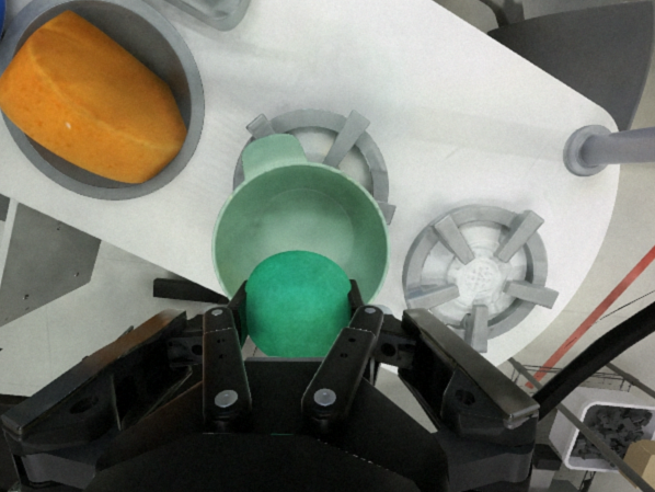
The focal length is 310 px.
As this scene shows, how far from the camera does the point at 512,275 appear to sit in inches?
11.11

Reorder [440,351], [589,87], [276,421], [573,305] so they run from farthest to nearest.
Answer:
[573,305] > [589,87] > [440,351] > [276,421]

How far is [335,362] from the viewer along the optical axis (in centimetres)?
9.2

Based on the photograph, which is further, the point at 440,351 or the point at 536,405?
the point at 440,351

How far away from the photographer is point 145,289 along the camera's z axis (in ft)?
3.92

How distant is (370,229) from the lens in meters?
0.23

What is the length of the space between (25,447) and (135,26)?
0.31 m

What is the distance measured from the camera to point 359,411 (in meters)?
0.08

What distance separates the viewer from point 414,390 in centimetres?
12.4

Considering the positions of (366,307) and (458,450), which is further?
(366,307)

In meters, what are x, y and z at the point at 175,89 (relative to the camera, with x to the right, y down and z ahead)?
(-0.150, -0.155, 0.296)

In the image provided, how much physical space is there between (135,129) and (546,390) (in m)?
0.27

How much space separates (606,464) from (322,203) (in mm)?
1732

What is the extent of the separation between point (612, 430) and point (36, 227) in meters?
1.79

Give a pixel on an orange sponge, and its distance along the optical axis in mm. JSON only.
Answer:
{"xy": [113, 101], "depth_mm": 216}

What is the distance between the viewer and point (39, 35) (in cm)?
19.2

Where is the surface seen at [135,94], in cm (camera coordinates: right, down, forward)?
(-15.5, -12.2, 24.1)

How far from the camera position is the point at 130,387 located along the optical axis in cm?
10.4
